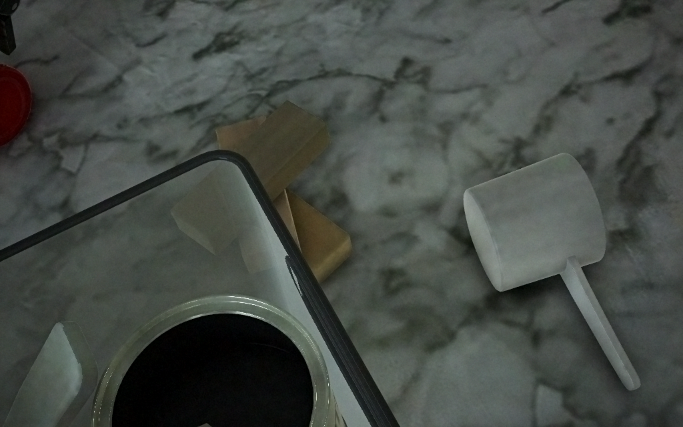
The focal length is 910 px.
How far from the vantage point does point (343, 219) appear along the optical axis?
429 mm

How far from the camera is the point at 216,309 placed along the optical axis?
0.331m

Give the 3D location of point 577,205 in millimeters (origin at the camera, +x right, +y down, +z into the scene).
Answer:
(95, -3, 364)

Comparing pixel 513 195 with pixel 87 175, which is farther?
pixel 87 175

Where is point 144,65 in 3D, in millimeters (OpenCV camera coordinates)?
(-110, -82, 505)

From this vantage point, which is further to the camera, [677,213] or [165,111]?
[165,111]

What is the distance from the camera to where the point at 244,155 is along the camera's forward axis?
0.399m

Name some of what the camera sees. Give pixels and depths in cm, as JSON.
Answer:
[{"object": "white plastic scoop", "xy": [532, 207], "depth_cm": 36.5}]

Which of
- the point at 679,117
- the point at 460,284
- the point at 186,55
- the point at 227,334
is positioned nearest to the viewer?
the point at 227,334

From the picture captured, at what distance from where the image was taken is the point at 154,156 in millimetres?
467

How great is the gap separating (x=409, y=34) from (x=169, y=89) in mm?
134

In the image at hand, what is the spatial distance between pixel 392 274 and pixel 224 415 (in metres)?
0.105

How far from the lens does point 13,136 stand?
484 millimetres

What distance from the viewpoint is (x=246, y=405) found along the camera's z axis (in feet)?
1.134

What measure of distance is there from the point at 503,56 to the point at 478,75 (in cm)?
1.8

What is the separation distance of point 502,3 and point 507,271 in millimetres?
190

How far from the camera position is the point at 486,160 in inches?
17.22

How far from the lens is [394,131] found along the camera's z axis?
0.455 m
